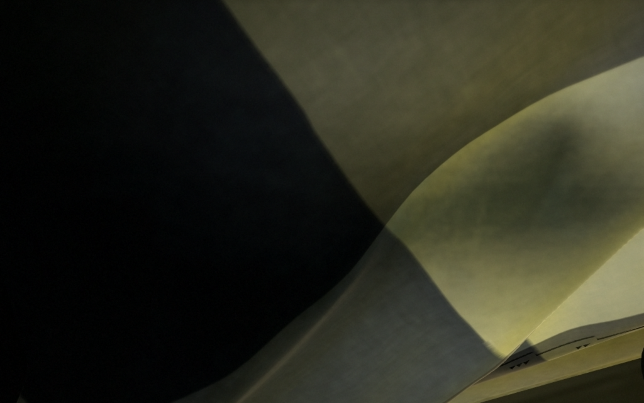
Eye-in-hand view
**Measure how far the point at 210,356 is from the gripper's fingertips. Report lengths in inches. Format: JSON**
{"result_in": 1.3}

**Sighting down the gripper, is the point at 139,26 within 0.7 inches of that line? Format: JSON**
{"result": false}

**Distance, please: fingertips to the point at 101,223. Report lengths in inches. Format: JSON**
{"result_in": 1.2}

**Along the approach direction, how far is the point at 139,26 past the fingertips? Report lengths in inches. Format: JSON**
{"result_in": 0.4}

